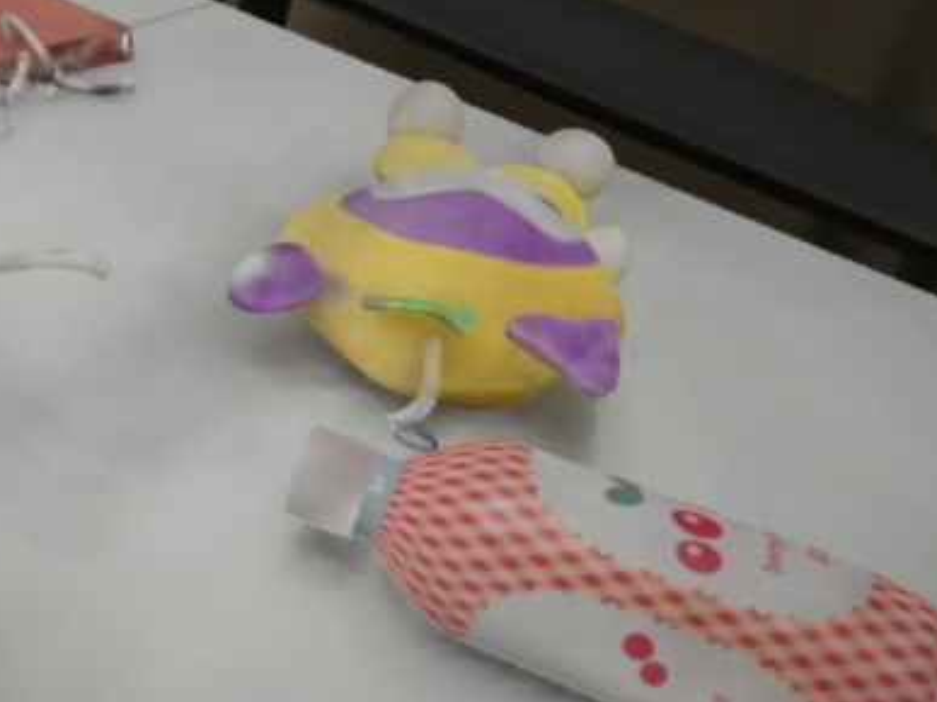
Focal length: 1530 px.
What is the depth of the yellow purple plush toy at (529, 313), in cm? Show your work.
Physical size: about 12.6 cm
Opposite edges: (372, 184), (617, 386)
Size in pixels = sqrt((617 - 372)^2 + (386 - 184)^2) = 318 px
Depth = focal length * physical size / size in pixels = 1530 * 12.6 / 318 = 60.6 cm
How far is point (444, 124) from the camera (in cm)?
69.0
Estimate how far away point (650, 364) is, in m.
0.696
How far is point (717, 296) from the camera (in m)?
0.785
